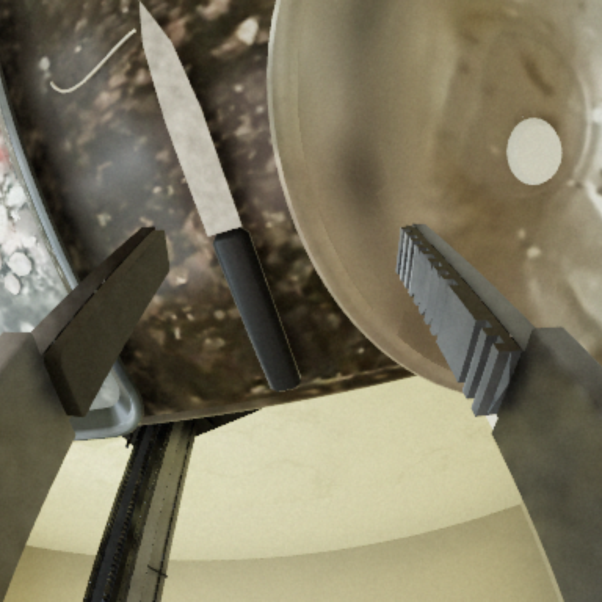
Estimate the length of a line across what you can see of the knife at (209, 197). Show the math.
Actual span: about 1.8 cm
Edge pixels: (195, 203), (230, 190)
Span in the image = sqrt((230 - 195)^2 + (203 - 190)^2) = 37 px
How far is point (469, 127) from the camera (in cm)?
15.9
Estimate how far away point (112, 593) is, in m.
0.595
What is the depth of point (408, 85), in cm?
14.1
